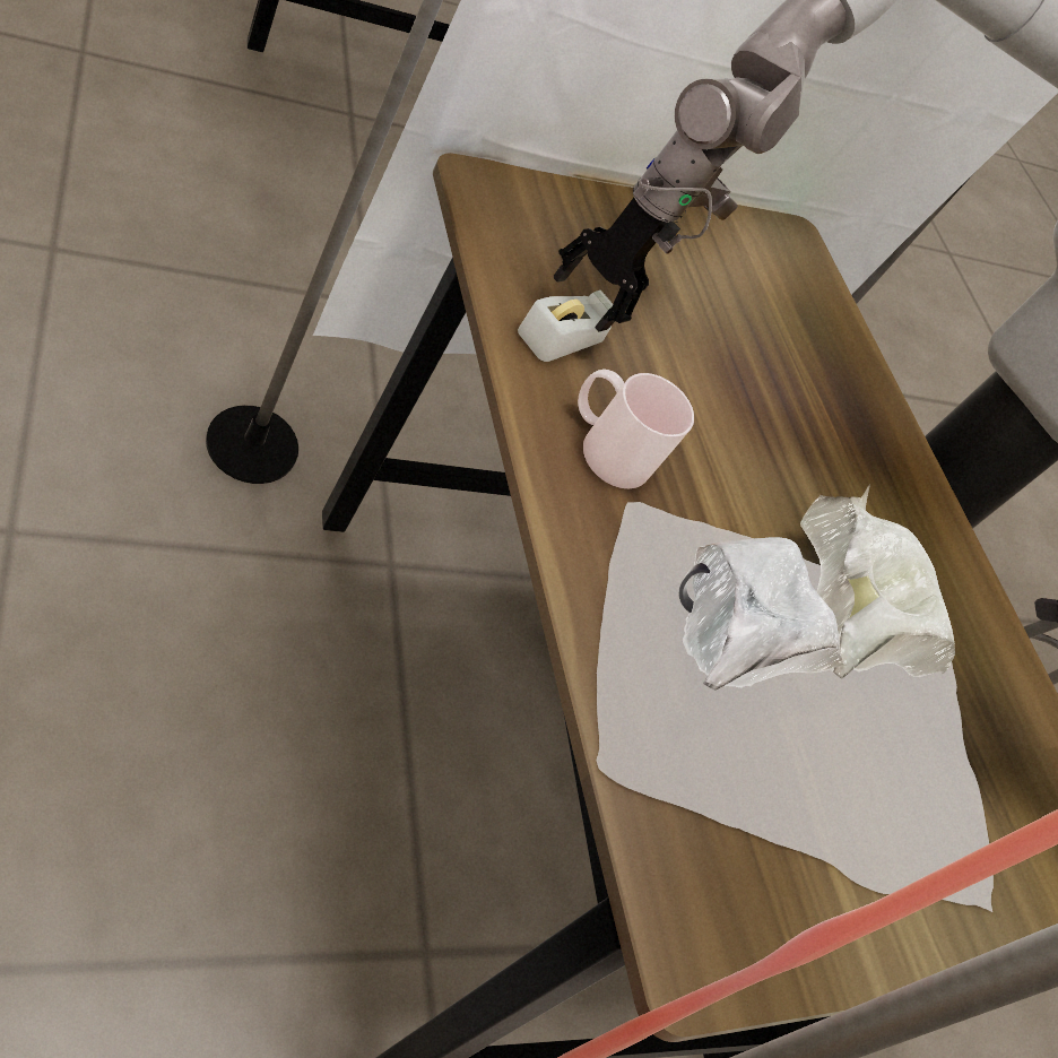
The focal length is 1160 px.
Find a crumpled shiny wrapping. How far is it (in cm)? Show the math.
Location: (869, 551)
Endpoints: (859, 497), (894, 663)
Size in pixels = √((894 - 859)² + (663 - 497)²) = 170 px
Real size ≈ 17.3 cm
Depth = focal length · real size / size in pixels = 1160 · 17.3 / 170 = 118.0 cm
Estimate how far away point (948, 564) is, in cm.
133.0
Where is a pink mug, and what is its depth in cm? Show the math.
Location: (668, 416)
Endpoints: (587, 463), (661, 377)
Size in pixels = √((661 - 587)² + (463 - 377)²) = 113 px
Real size ≈ 11.8 cm
Depth = focal length · real size / size in pixels = 1160 · 11.8 / 113 = 121.1 cm
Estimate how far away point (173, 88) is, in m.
2.523
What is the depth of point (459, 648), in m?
1.896
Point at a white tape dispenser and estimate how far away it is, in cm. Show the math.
Location: (556, 315)
Endpoints: (557, 296), (577, 351)
Size in pixels = √((577 - 557)² + (351 - 296)²) = 59 px
Real size ≈ 6.8 cm
Depth = focal length · real size / size in pixels = 1160 · 6.8 / 59 = 133.7 cm
